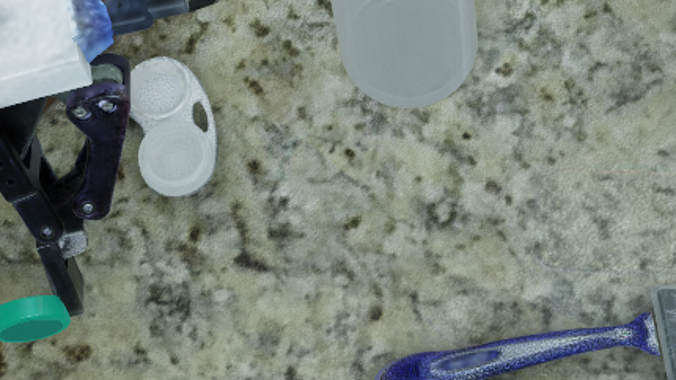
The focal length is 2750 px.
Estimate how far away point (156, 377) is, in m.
1.11
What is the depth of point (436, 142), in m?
1.15
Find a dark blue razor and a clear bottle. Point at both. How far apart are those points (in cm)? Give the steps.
Dark blue razor: at (414, 366), depth ≈ 109.4 cm
Clear bottle: at (426, 47), depth ≈ 109.3 cm
Difference across the image ≈ 12.7 cm
Depth difference = 109.4 - 109.3 = 0.1 cm
Straight-line distance = √(difference across the image² + depth difference²) = √(12.7² + 0.1²) = 12.7 cm
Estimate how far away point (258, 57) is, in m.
1.17
